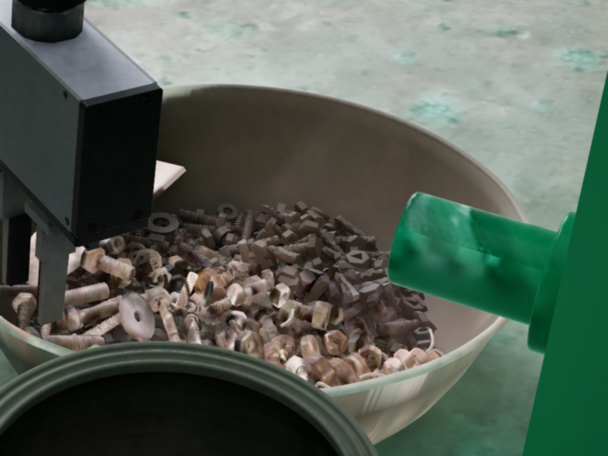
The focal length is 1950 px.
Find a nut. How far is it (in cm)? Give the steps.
Location: (281, 297)
Opposite edges: (271, 303), (288, 286)
Span in pixels = √((288 - 271)² + (303 - 286)²) = 24 px
Actual span ≈ 1.4 cm
Depth = focal length × actual span / span in pixels = 1950 × 1.4 / 24 = 113.8 cm
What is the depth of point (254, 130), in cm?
127.8
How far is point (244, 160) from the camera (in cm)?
128.3
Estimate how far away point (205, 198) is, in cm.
128.3
